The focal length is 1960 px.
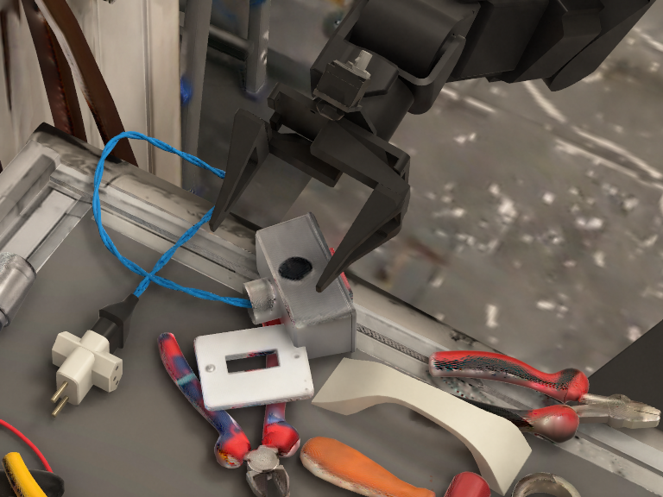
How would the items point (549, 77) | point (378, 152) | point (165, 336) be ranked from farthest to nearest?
point (549, 77)
point (165, 336)
point (378, 152)

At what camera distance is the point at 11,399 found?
134.5 centimetres

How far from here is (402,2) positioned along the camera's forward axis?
1308 millimetres

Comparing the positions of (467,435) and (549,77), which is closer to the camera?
(467,435)

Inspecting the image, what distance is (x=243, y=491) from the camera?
1.311 m

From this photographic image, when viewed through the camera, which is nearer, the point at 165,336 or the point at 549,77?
the point at 165,336

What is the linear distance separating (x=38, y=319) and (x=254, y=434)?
0.589ft

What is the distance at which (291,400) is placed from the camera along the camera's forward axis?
52.46 inches

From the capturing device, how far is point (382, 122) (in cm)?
129.2

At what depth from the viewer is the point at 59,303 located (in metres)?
1.399

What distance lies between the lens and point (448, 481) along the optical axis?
1328 mm

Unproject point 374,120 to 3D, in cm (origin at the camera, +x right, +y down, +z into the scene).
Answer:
(2.8, -8.4, 128.9)

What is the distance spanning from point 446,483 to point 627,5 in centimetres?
44.6

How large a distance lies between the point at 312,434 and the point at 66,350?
0.178 metres

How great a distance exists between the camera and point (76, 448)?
1323 mm

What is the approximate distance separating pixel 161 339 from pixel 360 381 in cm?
14.4

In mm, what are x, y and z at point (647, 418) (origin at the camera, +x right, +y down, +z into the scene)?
(217, 116, 1344)
